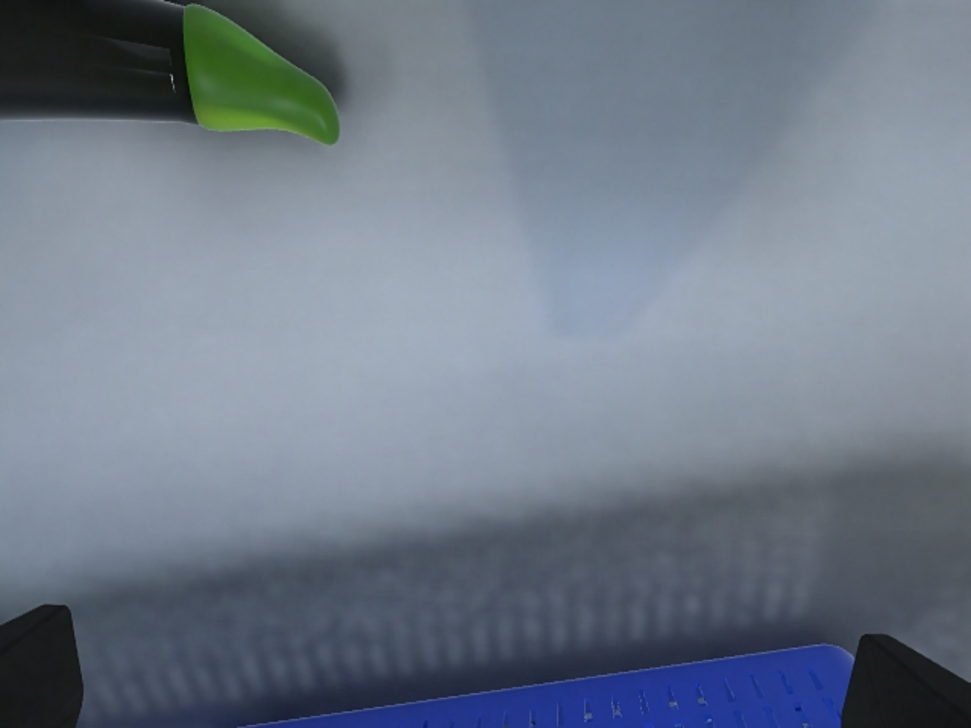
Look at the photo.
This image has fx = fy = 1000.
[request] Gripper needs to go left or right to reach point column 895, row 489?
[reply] Right
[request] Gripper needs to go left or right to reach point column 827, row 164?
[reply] Right
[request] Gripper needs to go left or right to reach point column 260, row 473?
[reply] Left
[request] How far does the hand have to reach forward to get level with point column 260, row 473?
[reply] Roughly 14.1 cm
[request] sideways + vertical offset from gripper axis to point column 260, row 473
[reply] Left: 5.9 cm, down: 6.0 cm
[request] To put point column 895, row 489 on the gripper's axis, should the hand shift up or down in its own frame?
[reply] Down
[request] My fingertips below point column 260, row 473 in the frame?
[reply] Yes
